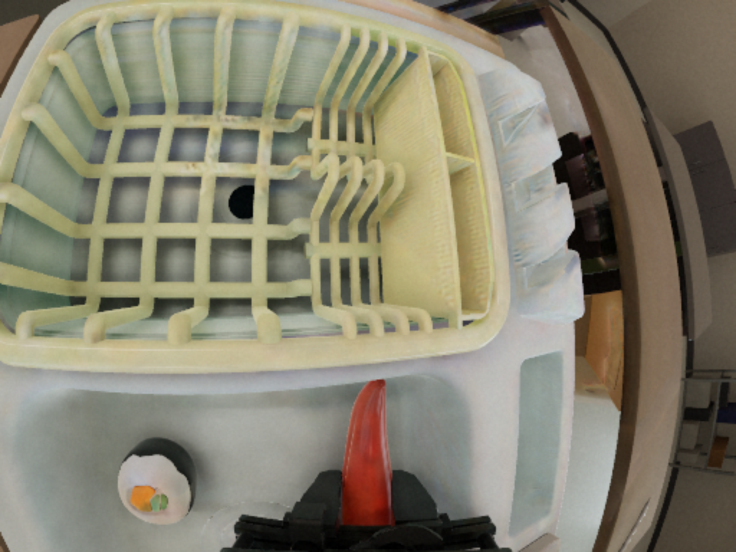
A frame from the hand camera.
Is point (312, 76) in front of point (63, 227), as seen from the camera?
No

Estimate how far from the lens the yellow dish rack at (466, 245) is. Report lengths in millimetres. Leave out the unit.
117

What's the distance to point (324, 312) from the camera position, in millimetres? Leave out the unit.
107

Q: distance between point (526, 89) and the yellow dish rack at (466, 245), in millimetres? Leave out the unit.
81

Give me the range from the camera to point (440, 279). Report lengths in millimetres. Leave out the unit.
106

